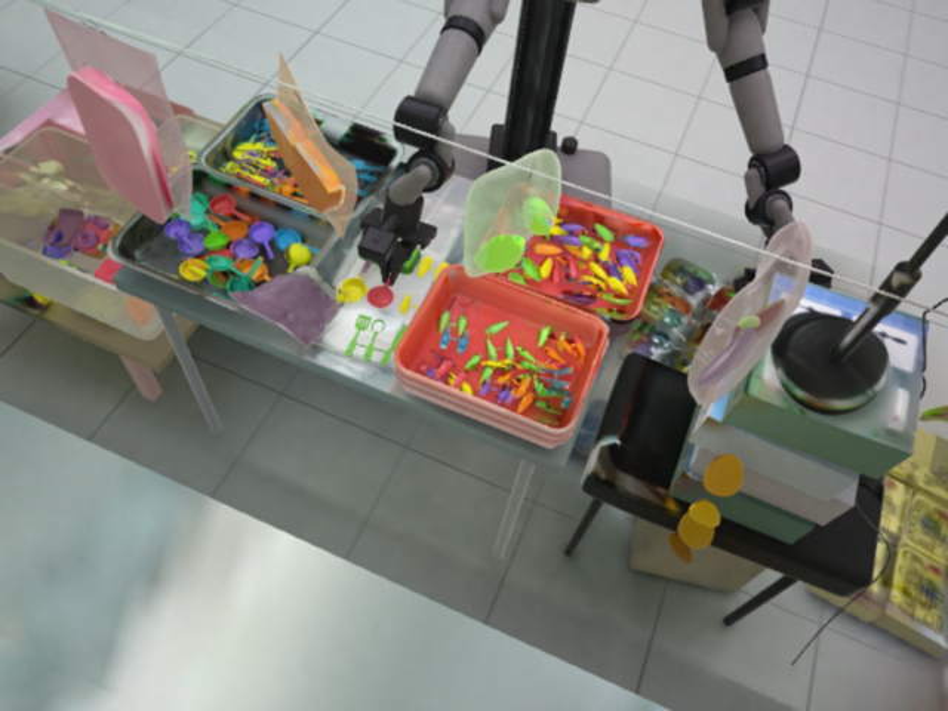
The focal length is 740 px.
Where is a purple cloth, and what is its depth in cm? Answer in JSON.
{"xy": [305, 292], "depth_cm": 108.7}
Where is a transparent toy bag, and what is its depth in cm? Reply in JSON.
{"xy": [688, 280], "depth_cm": 184.8}
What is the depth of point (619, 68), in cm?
239.3
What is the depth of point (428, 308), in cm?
106.6
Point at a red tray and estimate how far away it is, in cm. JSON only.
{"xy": [525, 307], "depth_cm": 109.9}
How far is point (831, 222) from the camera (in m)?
2.076
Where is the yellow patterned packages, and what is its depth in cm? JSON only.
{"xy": [928, 609], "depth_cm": 142.5}
